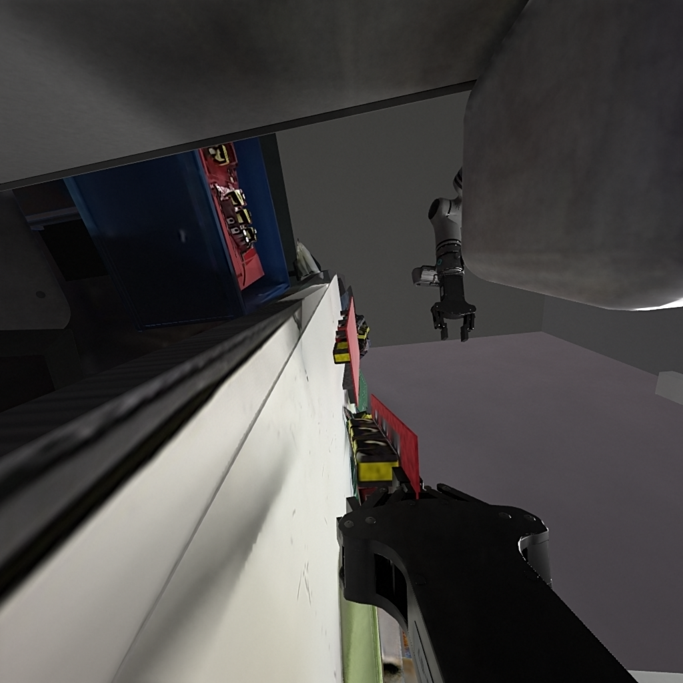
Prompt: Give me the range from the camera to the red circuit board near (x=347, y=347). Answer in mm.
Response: approx. 388 millimetres

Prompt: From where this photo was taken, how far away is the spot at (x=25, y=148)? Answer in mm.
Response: approx. 234 millimetres

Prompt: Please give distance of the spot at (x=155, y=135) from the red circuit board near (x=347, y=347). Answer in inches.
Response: approx. 12.5 inches

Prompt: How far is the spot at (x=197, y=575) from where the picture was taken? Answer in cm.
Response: approx. 8.2 centimetres

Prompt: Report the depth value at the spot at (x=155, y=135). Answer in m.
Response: approx. 0.243 metres

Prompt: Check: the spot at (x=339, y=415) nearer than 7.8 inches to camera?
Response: no

